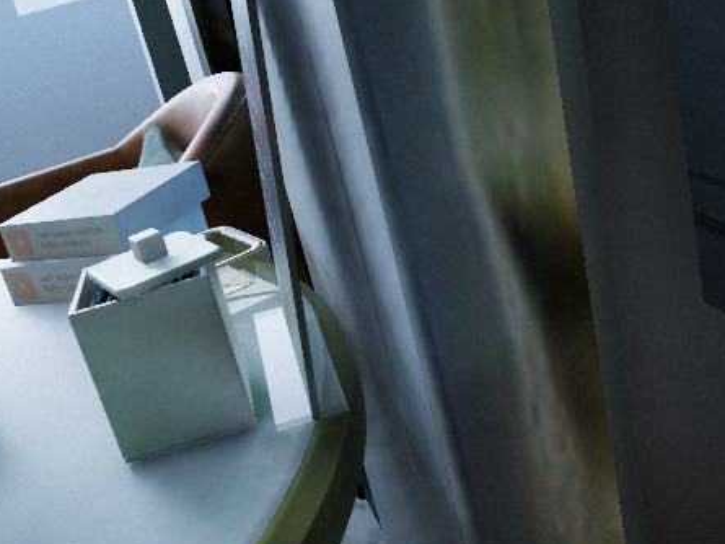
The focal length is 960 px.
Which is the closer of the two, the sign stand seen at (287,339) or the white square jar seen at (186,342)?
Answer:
white square jar
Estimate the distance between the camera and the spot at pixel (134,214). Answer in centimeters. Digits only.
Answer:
71
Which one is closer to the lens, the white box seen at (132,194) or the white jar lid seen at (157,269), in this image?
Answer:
white jar lid
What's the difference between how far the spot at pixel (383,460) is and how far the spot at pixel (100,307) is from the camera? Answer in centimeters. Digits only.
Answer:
19
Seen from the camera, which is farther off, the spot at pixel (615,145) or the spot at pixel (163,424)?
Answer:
spot at pixel (163,424)
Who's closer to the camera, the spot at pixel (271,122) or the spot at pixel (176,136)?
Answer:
spot at pixel (271,122)
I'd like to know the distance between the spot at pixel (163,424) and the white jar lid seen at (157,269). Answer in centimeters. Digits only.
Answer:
8
